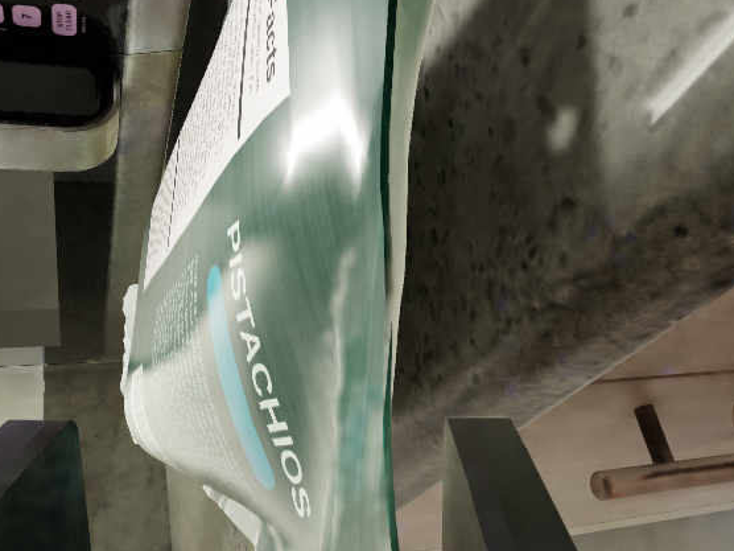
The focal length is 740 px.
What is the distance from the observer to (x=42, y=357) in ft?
2.02

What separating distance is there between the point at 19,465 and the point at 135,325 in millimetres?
179

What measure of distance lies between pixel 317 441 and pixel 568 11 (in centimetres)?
8.2

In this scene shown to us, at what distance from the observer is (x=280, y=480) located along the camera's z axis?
5.25 inches

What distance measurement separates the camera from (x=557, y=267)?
129mm

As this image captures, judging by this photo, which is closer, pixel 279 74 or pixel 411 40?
pixel 411 40

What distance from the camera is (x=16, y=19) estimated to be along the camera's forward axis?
31.8 cm

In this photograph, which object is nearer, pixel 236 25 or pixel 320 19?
pixel 320 19

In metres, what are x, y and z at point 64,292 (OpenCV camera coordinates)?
(-0.217, 0.012, 0.529)

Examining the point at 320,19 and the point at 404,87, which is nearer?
the point at 404,87

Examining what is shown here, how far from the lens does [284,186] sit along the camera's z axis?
116 millimetres

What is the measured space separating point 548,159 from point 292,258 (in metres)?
0.05

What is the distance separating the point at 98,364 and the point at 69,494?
2.096 ft

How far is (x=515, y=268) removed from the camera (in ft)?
0.46

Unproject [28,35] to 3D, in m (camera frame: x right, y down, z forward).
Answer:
(-0.149, -0.106, 0.327)

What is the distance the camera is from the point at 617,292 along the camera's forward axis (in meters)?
0.12

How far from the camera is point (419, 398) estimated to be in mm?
180
